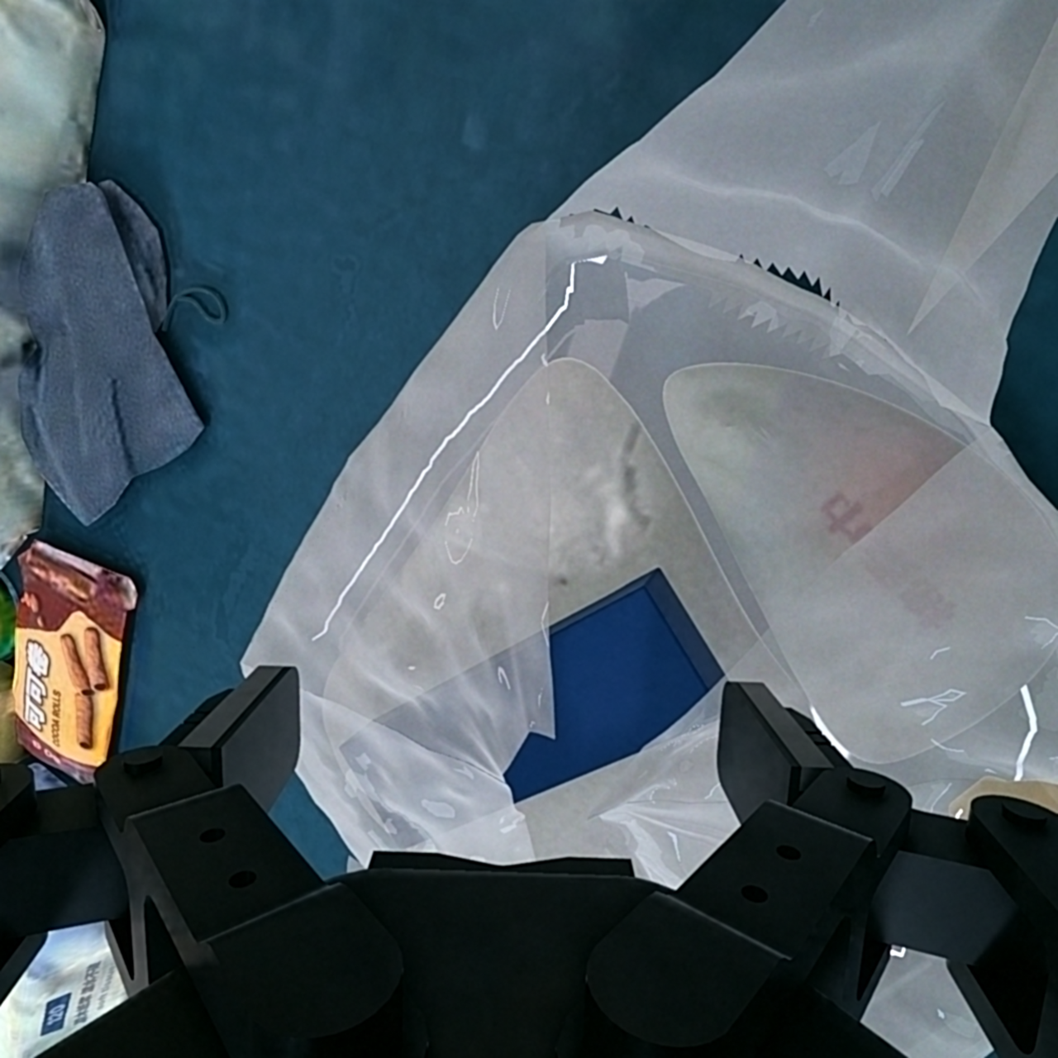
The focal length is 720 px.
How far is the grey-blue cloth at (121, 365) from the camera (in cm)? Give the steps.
Real size ≈ 16.2 cm
Endpoints: (121, 493), (123, 191)
Size in pixels = √((123 − 121)² + (493 − 191)²) = 302 px
Distance from the camera = focal length × real size / size in pixels = 720 × 16.2 / 302 = 38.6 cm
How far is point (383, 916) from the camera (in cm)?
7.4
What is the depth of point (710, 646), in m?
0.272
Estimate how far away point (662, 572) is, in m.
0.261
